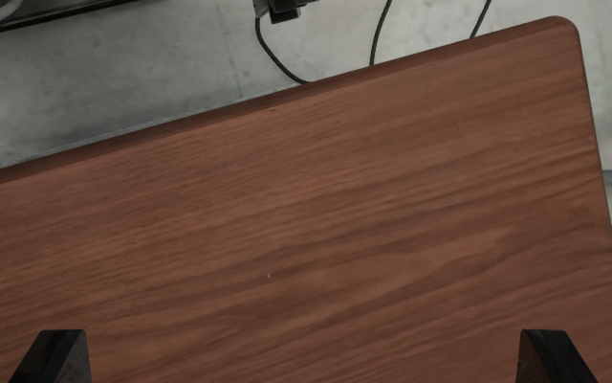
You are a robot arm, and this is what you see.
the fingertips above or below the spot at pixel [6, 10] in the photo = below
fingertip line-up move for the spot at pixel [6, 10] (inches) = left: 6.5, then up: 1.4
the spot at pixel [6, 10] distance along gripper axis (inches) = 11.0
